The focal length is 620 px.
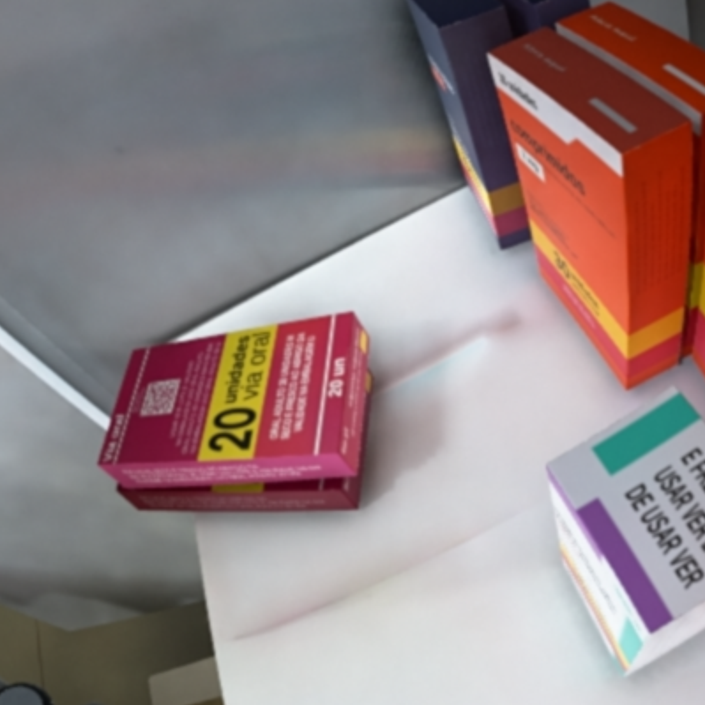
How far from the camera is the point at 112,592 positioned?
22.74 inches

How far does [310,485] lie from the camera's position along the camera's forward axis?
9.48 inches

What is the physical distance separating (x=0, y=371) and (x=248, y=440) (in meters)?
0.180

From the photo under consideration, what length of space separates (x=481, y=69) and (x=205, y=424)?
182 mm

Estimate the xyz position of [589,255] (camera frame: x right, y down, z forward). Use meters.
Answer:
(0.084, -0.034, 0.206)

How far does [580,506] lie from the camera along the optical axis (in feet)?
0.424

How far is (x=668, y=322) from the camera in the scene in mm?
207

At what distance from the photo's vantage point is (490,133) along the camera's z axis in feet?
0.804

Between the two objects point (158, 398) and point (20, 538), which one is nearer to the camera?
point (158, 398)

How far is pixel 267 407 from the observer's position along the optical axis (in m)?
0.245

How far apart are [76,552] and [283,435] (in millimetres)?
372

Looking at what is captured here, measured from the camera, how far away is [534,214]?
9.63 inches

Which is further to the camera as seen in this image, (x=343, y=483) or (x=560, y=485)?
(x=343, y=483)

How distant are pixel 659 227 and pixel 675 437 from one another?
7.1cm

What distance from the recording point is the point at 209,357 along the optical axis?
27.4 cm

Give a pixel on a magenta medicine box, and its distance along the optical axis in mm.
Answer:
(253,405), 248 mm

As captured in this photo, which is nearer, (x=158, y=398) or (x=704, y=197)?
(x=704, y=197)

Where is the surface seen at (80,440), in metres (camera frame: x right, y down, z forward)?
(-0.179, 0.059, 0.378)

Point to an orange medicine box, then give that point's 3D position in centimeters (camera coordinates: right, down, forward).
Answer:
(583, 128), at (6.5, -6.1, 15.6)
